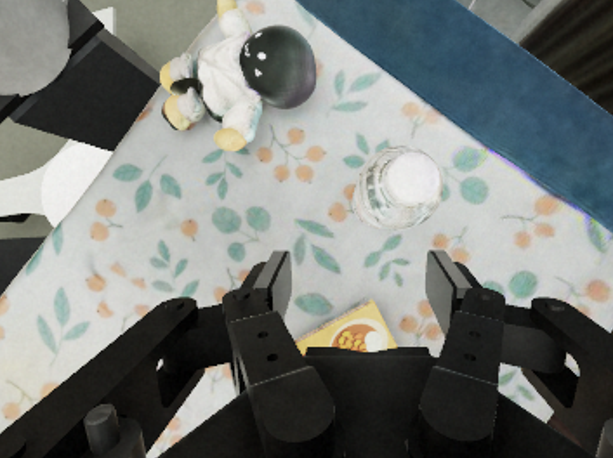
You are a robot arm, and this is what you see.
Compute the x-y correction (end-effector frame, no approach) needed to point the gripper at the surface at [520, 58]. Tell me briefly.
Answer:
20.3 cm to the right and 13.2 cm up, roughly.
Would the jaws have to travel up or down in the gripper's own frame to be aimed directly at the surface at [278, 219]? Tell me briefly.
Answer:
Move down.
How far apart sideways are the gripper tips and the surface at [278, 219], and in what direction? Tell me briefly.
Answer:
Around 8.5 cm to the left.
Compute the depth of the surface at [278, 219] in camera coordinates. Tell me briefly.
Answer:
It's roughly 41.0 cm from the lens.
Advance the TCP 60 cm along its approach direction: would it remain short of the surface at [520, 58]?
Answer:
no
